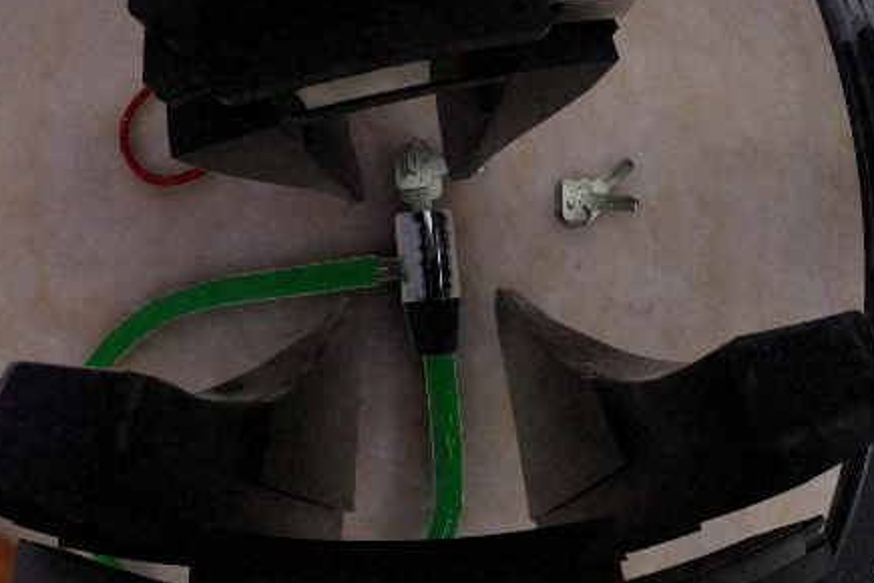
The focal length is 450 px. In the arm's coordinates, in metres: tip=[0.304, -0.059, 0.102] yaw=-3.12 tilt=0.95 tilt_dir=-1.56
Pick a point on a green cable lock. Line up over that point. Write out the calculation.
Green cable lock: pixel (416, 242)
Where the gripper would land: (425, 289)
Error right in the image ~ -0.003 m
Error up in the image ~ 0.018 m
Image right, in the arm's axes = (cos(yaw), sin(yaw)) = (cos(-3.12), sin(-3.12)) = (-1.000, -0.022)
Image up, in the arm's axes = (-sin(yaw), cos(yaw)) = (0.022, -1.000)
Move = error right * image right + error up * image up = -0.003 * (-1.000, -0.022) + 0.018 * (0.022, -1.000) = (0.003, -0.018) m
New position = tip + move = (0.304, -0.059) + (0.003, -0.018) = (0.307, -0.077) m
Length of the move = sqrt(0.003**2 + (-0.018)**2) = 0.018 m
Lined up before moving (within 0.02 m)? 0.018 < 0.02, so yes
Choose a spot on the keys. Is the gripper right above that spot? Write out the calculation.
Keys: pixel (593, 198)
Where the gripper would land: (425, 289)
Error right in the image ~ 0.076 m
Error up in the image ~ 0.033 m
Image right, in the arm's axes = (cos(yaw), sin(yaw)) = (cos(-3.12), sin(-3.12)) = (-1.000, -0.022)
Image up, in the arm's axes = (-sin(yaw), cos(yaw)) = (0.022, -1.000)
Move = error right * image right + error up * image up = 0.076 * (-1.000, -0.022) + 0.033 * (0.022, -1.000) = (-0.075, -0.035) m
New position = tip + move = (0.304, -0.059) + (-0.075, -0.035) = (0.229, -0.094) m
Length of the move = sqrt((-0.075)**2 + (-0.035)**2) = 0.083 m
Lined up (within 0.02 m)? 0.083 >= 0.02, so no
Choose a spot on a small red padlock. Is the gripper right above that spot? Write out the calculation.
Small red padlock: pixel (193, 171)
Where the gripper would land: (425, 289)
Error right in the image ~ -0.103 m
Error up in the image ~ 0.059 m
Image right, in the arm's axes = (cos(yaw), sin(yaw)) = (cos(-3.12), sin(-3.12)) = (-1.000, -0.022)
Image up, in the arm's axes = (-sin(yaw), cos(yaw)) = (0.022, -1.000)
Move = error right * image right + error up * image up = -0.103 * (-1.000, -0.022) + 0.059 * (0.022, -1.000) = (0.104, -0.057) m
New position = tip + move = (0.304, -0.059) + (0.104, -0.057) = (0.408, -0.116) m
Length of the move = sqrt(0.104**2 + (-0.057)**2) = 0.119 m
Lined up (within 0.02 m)? 0.119 >= 0.02, so no
